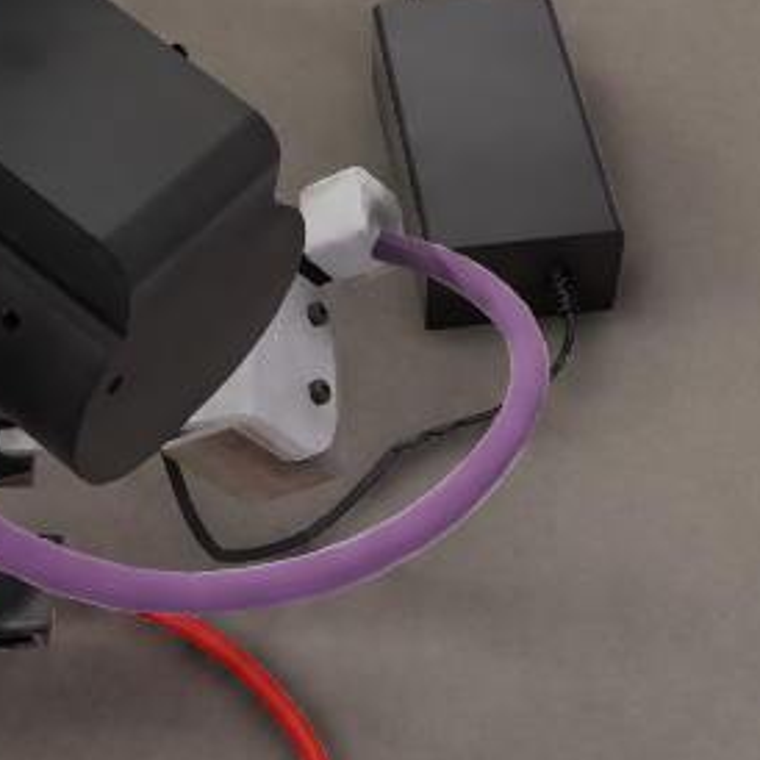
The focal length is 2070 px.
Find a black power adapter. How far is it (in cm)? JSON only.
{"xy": [536, 153], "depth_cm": 62.2}
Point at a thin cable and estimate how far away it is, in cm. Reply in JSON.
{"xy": [270, 550], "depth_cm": 55.5}
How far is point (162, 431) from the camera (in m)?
0.36
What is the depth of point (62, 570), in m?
0.29
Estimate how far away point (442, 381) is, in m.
0.61
